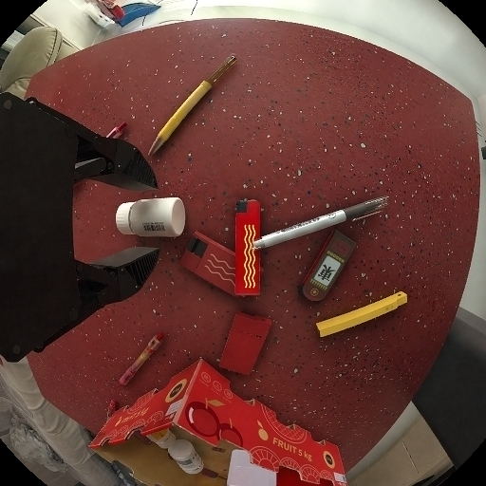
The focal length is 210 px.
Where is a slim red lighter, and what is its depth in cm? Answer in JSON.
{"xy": [250, 218], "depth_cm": 17.6}
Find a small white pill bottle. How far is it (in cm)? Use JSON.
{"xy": [172, 217], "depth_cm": 16.3}
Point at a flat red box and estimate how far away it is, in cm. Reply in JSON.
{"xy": [233, 356], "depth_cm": 19.7}
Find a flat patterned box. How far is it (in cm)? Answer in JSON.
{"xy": [316, 282], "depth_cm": 18.0}
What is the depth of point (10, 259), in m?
0.036
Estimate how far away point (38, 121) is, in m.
0.038
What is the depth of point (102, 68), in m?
0.178
